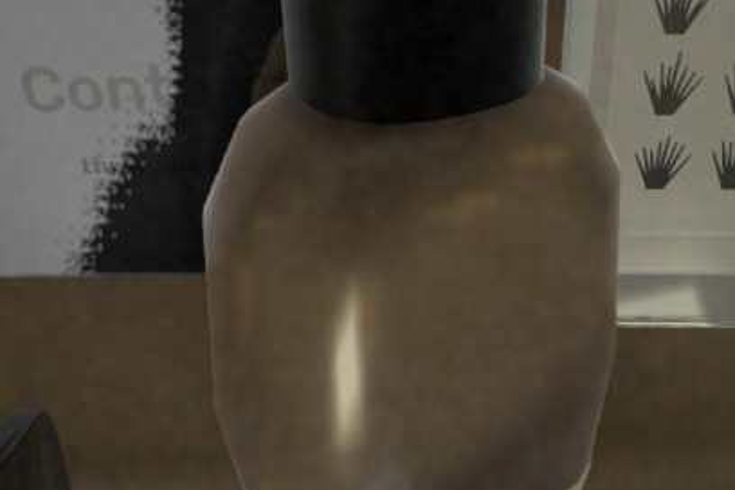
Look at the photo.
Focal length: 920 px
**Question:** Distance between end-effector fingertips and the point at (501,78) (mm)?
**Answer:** 41 mm, roughly.

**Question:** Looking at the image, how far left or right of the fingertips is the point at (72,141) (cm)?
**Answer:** About 4.2 cm left, I think.

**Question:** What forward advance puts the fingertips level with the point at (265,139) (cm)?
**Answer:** The point at (265,139) is 1.2 cm ahead.

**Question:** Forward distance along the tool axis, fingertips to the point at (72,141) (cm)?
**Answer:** 3.4 cm in the pointing direction.

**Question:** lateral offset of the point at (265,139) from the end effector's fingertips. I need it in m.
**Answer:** About 0.014 m left.

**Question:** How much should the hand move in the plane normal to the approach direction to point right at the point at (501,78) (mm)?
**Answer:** It's 9 mm right and 38 mm up in the gripper's frame.

